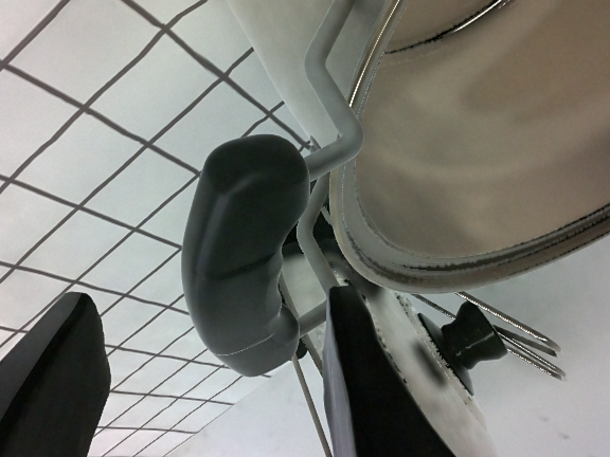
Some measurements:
Report the depth value at the black rack at x=531, y=331. Answer in centimetres.
About 30.5 centimeters
Looking at this photo, is pixel x=534, y=117 farther from the camera than pixel x=13, y=122? (Y/N)
Y
Who is nearer to the camera, pixel x=256, y=235 or pixel x=311, y=351?
Pixel x=256, y=235
need distance pixel x=256, y=235 to the black rack at x=531, y=331
Answer in centimetres.
About 22.5 centimeters
